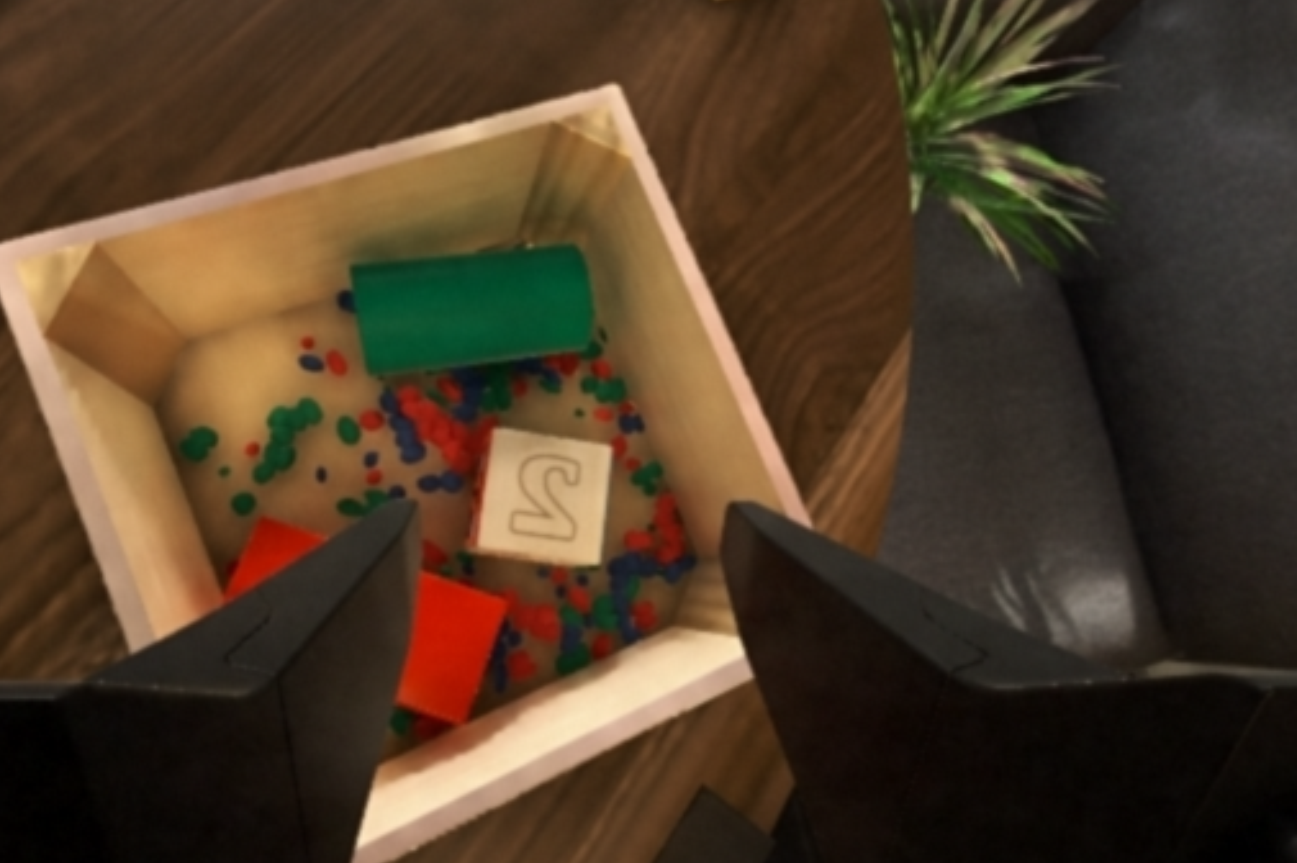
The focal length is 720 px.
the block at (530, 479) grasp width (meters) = 0.035
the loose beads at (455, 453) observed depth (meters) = 0.196
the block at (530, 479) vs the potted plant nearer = block
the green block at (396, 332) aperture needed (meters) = 0.027
